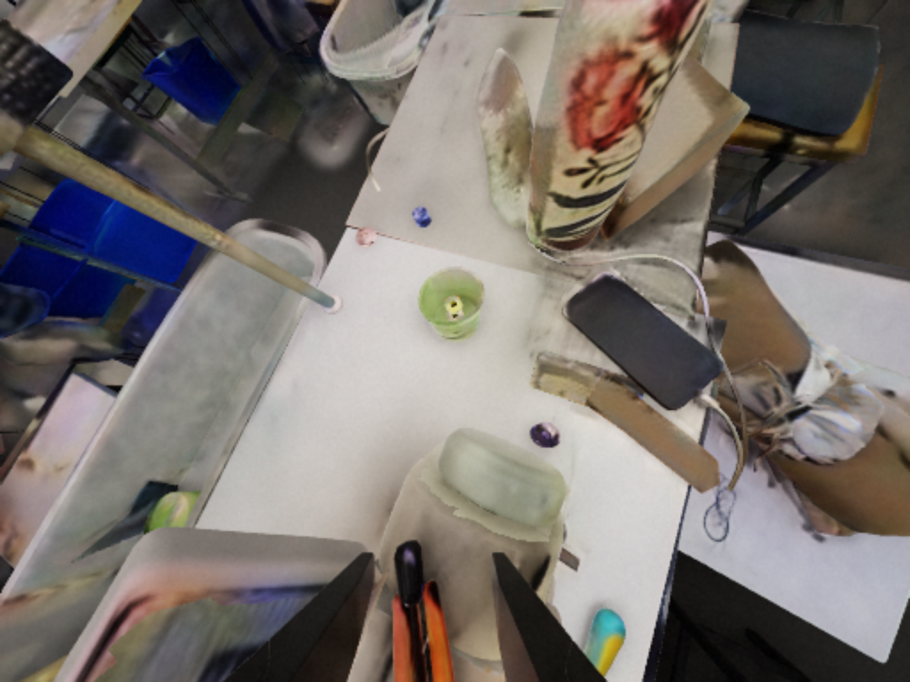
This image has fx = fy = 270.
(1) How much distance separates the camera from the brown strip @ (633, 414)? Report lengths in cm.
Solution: The camera's distance to the brown strip @ (633, 414) comes out to 30 centimeters.
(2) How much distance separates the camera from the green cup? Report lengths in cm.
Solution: The camera's distance to the green cup comes out to 36 centimeters.
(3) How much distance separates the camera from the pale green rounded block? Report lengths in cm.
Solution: The camera's distance to the pale green rounded block comes out to 14 centimeters.
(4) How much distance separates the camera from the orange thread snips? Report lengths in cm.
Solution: The camera's distance to the orange thread snips comes out to 11 centimeters.
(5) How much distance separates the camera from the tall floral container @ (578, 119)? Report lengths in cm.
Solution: The camera's distance to the tall floral container @ (578, 119) comes out to 20 centimeters.
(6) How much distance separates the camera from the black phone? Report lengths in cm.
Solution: The camera's distance to the black phone comes out to 31 centimeters.
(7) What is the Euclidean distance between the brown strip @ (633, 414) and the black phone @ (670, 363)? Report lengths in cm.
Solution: The direct distance between the brown strip @ (633, 414) and the black phone @ (670, 363) works out to 7 centimeters.
